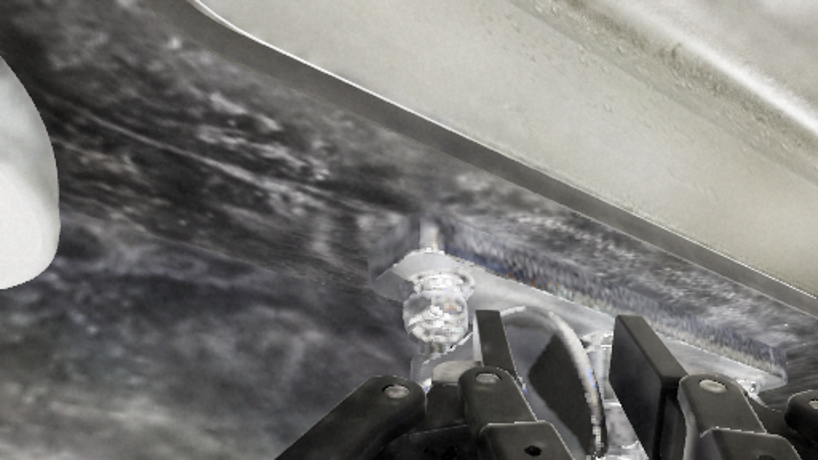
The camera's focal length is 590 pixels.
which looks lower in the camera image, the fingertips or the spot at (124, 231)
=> The fingertips
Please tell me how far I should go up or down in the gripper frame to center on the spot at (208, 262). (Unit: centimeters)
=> 1 cm down
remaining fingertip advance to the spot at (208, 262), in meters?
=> About 0.10 m
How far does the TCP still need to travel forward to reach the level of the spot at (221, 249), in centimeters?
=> About 10 cm
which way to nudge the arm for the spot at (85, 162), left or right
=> Left
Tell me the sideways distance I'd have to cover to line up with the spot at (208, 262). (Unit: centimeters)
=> 14 cm left
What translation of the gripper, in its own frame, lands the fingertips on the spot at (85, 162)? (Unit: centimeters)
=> 17 cm left; 4 cm up; 6 cm forward
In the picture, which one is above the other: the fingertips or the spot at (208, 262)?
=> The spot at (208, 262)
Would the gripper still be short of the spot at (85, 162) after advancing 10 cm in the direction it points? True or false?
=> False
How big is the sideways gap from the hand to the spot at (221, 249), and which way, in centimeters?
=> 13 cm left
